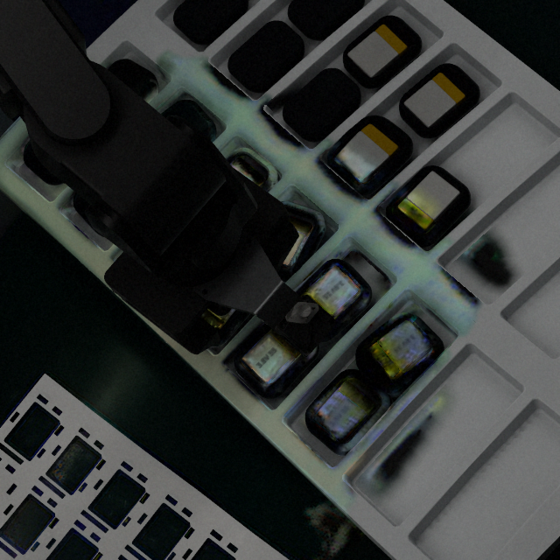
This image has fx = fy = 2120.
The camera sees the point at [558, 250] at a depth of 1.31 m.
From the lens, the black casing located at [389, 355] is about 1.31 m away.
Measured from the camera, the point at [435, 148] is 1.36 m away.
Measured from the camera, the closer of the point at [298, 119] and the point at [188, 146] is the point at [188, 146].
